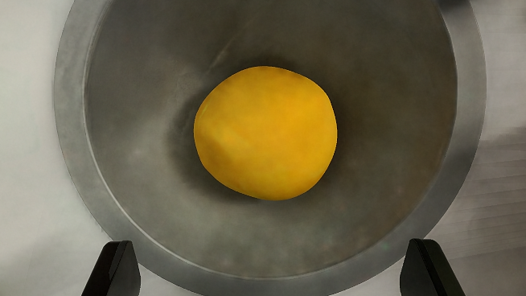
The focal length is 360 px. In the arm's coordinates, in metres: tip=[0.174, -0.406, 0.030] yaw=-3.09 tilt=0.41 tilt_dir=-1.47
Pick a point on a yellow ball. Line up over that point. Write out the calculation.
Yellow ball: pixel (269, 135)
Where the gripper would land: (269, 190)
Offset right in the picture ≈ -0.001 m
Offset up in the picture ≈ 0.025 m
Picture right, in the arm's axes = (cos(yaw), sin(yaw)) = (cos(-3.09), sin(-3.09)) = (-0.999, -0.052)
Picture up, in the arm's axes = (-sin(yaw), cos(yaw)) = (0.052, -0.999)
Move = offset right * picture right + offset up * picture up = -0.001 * (-0.999, -0.052) + 0.025 * (0.052, -0.999) = (0.002, -0.025) m
Target = tip + move = (0.174, -0.406) + (0.002, -0.025) = (0.176, -0.431) m
Distance to move = sqrt(0.002^2 + (-0.025)^2) = 0.025 m
Lined up already (within 0.02 m)? 0.025 >= 0.02, so no
